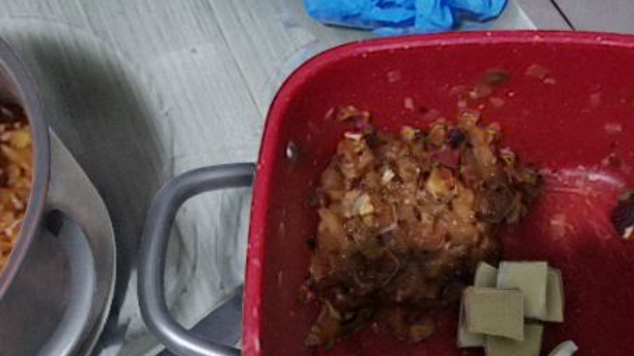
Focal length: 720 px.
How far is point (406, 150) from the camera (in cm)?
41.5
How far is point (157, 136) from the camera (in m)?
0.470
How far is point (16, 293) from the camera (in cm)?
31.0
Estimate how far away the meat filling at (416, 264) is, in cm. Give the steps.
True span ≈ 12.3 cm
Endpoints: (405, 129), (423, 338)
Apparent span = √((423 − 405)² + (338 − 129)²) = 210 px
Distance from the camera = focal length × true span ÷ apparent span = 720 × 12.3 ÷ 210 = 42.2 cm
